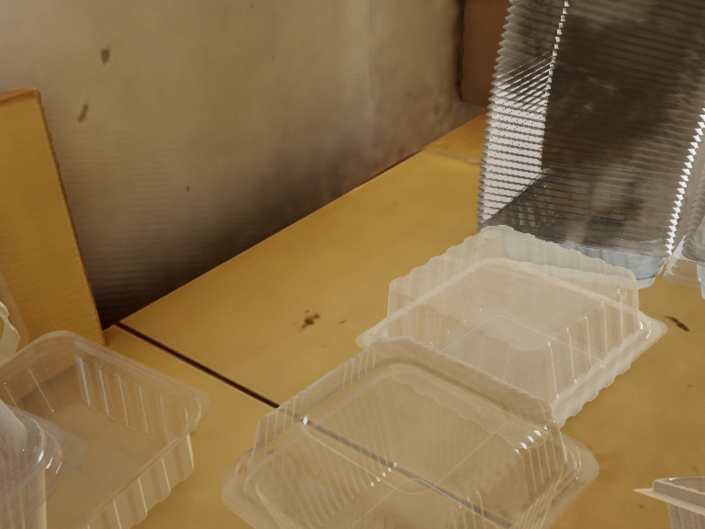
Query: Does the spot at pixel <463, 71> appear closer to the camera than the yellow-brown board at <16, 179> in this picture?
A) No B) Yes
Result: A
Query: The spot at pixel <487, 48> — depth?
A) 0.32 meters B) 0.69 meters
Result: B
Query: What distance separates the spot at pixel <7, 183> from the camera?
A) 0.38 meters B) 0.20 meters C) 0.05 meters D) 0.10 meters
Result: A
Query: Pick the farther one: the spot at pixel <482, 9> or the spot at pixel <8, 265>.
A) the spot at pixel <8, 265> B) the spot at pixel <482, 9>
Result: B
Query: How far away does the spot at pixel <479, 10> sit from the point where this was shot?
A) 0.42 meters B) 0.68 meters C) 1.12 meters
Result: B
